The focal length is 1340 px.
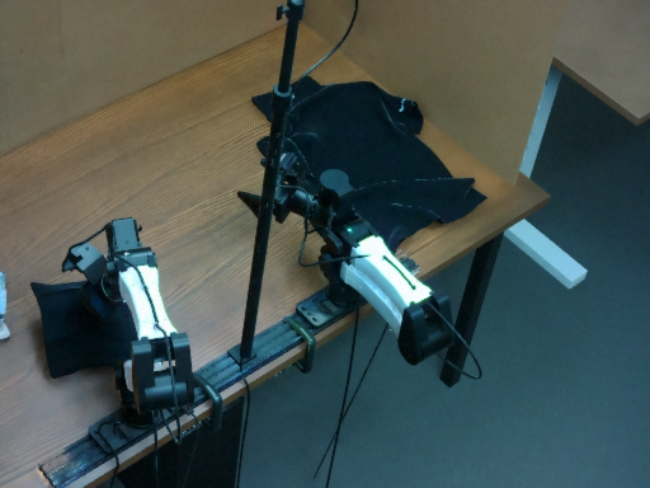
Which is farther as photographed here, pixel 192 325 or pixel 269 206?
pixel 192 325

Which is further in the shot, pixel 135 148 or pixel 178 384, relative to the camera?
pixel 135 148

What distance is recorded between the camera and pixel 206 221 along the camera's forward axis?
2884mm

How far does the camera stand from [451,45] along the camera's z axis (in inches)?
118.12

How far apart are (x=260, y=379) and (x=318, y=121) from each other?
29.64 inches

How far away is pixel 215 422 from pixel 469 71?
0.995m

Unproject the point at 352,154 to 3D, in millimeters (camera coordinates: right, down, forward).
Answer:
(62, -204, 3066)

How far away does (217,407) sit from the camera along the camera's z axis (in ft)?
8.321

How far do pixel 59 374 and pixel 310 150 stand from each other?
2.710ft

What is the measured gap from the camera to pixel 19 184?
9.507 feet

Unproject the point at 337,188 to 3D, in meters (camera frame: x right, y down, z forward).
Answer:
(0.023, -0.106, 2.570)

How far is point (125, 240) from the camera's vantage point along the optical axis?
235.2 cm

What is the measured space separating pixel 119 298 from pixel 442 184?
35.78 inches

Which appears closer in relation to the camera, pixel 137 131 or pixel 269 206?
pixel 269 206

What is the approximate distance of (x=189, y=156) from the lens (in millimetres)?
3013

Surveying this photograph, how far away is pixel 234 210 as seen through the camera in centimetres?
291.6

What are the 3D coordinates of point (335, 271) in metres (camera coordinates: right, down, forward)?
(0.021, 0.054, 2.658)

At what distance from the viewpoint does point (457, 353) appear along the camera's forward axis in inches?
137.09

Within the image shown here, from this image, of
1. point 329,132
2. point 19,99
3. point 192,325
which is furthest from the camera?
point 329,132

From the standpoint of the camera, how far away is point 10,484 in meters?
2.398

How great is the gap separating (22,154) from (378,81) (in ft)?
2.864

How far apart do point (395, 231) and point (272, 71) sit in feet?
1.935

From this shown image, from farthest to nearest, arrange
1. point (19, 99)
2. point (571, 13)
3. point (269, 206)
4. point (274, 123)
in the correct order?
point (571, 13) > point (19, 99) > point (269, 206) > point (274, 123)
